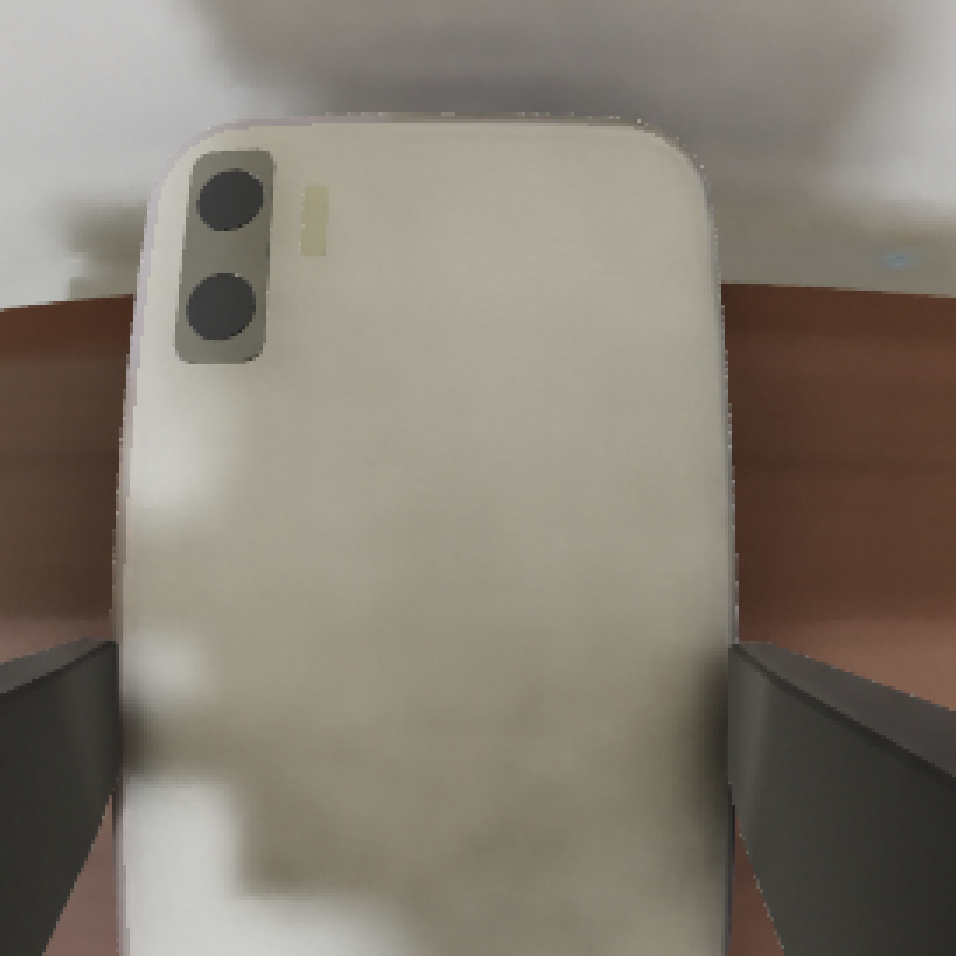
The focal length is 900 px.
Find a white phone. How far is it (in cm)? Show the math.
Position in the image: (372, 712)
Endpoints: (119, 686), (727, 686)
Apparent span = 727 - 119 = 608 px
Actual span ~ 6.1 cm
Depth = focal length * actual span / apparent span = 900 * 6.1 / 608 = 9.0 cm
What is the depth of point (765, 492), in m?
0.149
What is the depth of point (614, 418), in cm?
9.0
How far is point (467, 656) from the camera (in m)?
0.087
